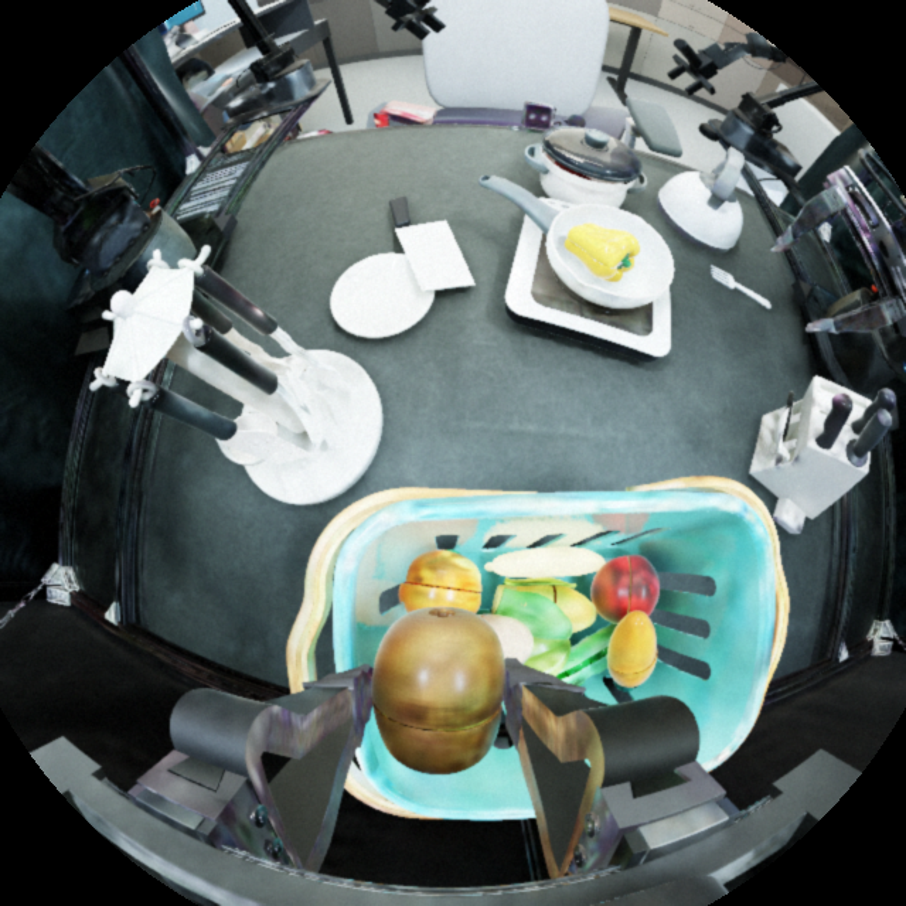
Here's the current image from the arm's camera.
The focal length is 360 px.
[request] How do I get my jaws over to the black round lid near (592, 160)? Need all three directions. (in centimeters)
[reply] right: 15.0 centimeters, up: 40.4 centimeters, forward: 9.5 centimeters
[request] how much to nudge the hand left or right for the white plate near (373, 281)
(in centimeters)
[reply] left: 7.3 centimeters
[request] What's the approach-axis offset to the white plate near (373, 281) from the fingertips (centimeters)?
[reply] 16.8 centimeters
